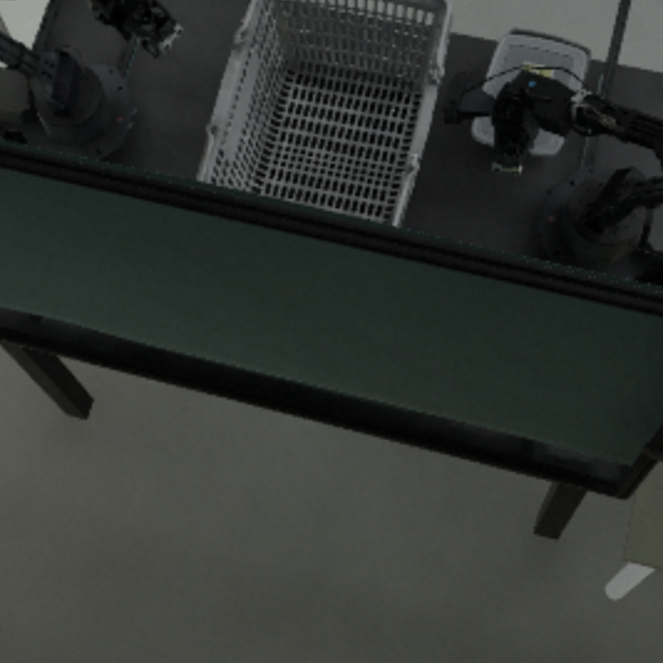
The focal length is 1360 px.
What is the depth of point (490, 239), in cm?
232.8
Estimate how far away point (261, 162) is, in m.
2.414
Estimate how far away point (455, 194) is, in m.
2.362
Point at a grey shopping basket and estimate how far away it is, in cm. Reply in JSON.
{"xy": [440, 6], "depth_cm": 220.7}
